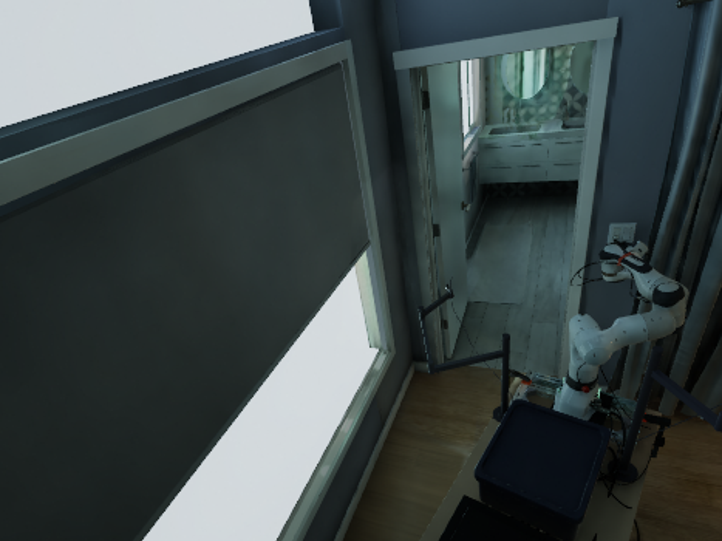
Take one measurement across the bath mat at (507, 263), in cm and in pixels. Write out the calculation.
Actual span: about 55.6 cm
Endpoints: (473, 258), (528, 266)
Span in pixels = sqrt((528 - 473)^2 + (266 - 258)^2) = 56 px
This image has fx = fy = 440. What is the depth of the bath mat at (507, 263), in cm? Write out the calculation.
Depth = focal length * actual span / span in pixels = 440 * 55.6 / 56 = 436.9 cm
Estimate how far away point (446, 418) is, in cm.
298.4
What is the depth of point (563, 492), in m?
1.488
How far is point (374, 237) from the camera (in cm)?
233.1
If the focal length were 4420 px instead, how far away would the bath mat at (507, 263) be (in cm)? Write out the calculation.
Depth = focal length * actual span / span in pixels = 4420 * 55.6 / 56 = 4388.4 cm
